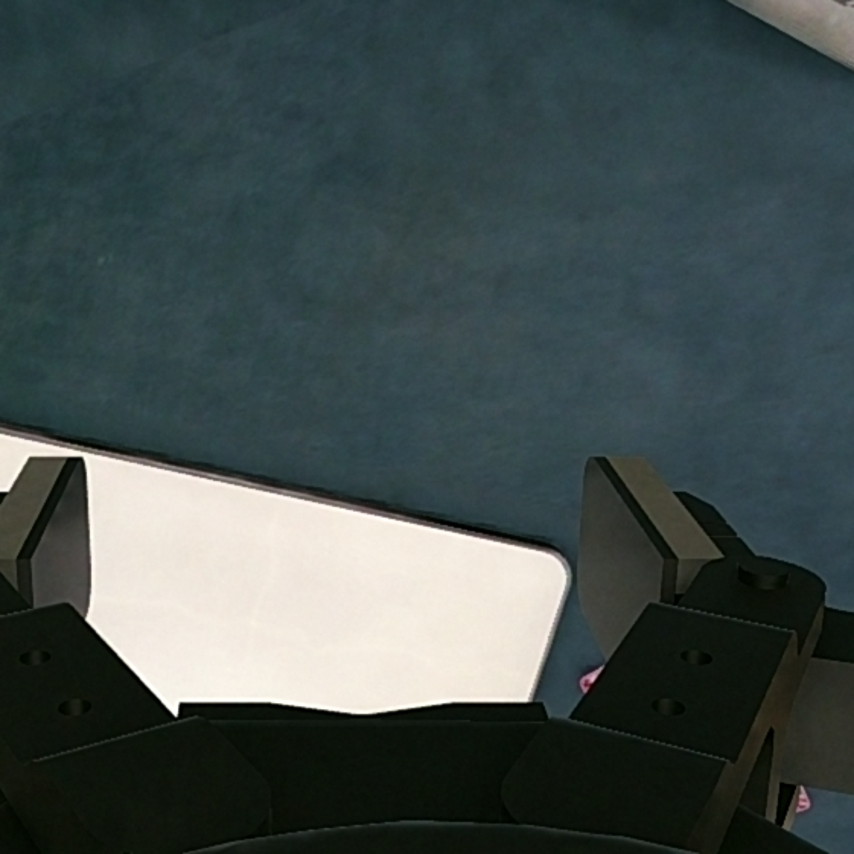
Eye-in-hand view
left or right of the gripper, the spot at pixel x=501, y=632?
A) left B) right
B
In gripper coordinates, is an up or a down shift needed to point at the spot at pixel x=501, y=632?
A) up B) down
B
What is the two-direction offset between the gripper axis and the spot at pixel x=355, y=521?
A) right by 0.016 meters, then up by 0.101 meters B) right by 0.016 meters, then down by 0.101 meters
B
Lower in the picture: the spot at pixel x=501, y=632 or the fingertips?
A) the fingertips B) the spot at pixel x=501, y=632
B
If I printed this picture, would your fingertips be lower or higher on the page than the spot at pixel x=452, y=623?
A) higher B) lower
A
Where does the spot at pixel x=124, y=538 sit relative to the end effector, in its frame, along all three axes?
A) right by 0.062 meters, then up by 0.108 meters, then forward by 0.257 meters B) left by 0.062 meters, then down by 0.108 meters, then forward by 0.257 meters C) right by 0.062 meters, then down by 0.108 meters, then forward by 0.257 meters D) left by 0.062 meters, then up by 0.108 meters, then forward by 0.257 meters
B
